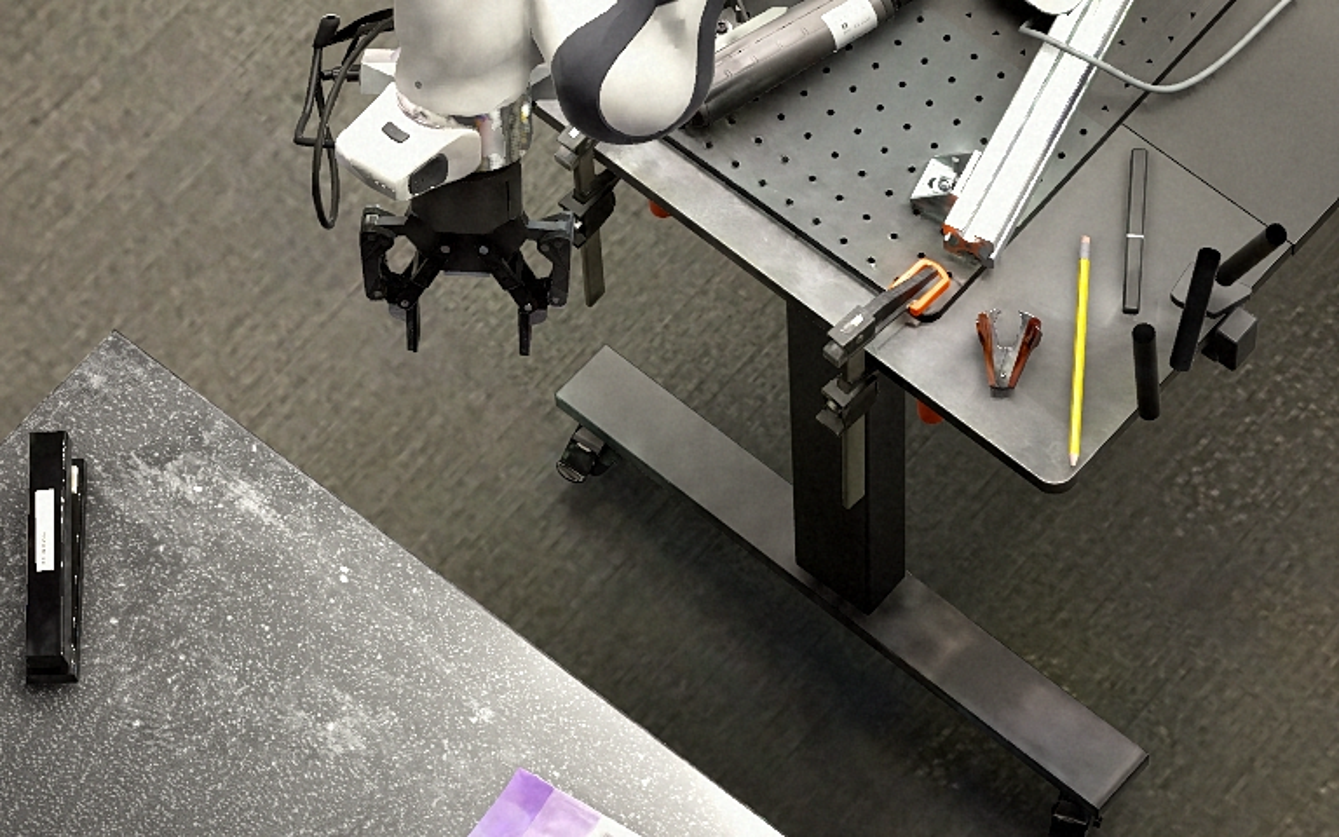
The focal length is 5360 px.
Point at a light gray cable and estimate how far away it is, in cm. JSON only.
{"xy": [1250, 34], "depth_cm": 391.6}
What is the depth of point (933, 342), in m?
3.818
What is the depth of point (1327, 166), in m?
3.868
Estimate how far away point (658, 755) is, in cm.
356.3
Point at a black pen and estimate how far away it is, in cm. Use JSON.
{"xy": [1137, 231], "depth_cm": 384.1}
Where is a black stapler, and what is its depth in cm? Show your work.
Pixel: (63, 628)
Edge pixels: (53, 683), (58, 430)
Size in the image = sqrt((58 - 53)**2 + (683 - 430)**2) = 253 px
Actual size ~ 17.2 cm
Depth = focal length * actual size / size in the image = 5360 * 17.2 / 253 = 364.4 cm
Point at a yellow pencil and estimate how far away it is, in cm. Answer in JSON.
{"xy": [1074, 450], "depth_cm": 376.4}
